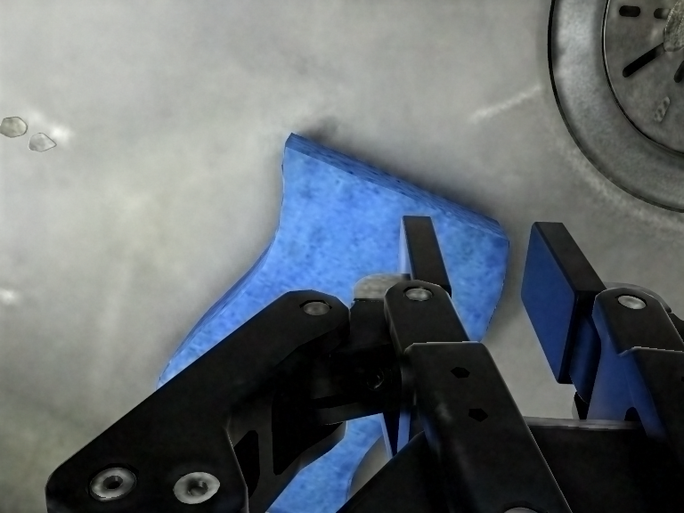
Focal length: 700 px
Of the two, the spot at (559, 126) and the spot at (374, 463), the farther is the spot at (374, 463).
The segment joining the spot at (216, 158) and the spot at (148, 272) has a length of 0.045 metres.
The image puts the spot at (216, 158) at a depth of 0.212 metres.
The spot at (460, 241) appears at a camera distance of 0.197 metres.
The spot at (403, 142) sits 0.211 metres from the camera.
